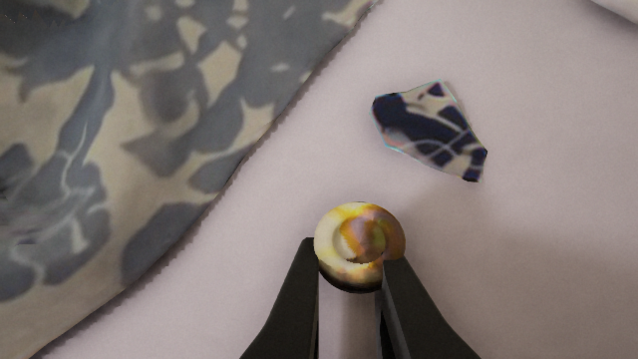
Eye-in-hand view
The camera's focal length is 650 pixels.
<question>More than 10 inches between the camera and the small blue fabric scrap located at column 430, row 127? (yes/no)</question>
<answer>No</answer>
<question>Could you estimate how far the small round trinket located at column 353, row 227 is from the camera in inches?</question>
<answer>It's about 5.1 inches away.</answer>
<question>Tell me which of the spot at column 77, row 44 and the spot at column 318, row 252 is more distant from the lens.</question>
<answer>The farther one is the spot at column 77, row 44.</answer>
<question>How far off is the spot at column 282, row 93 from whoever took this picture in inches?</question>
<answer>That's 6.5 inches.</answer>
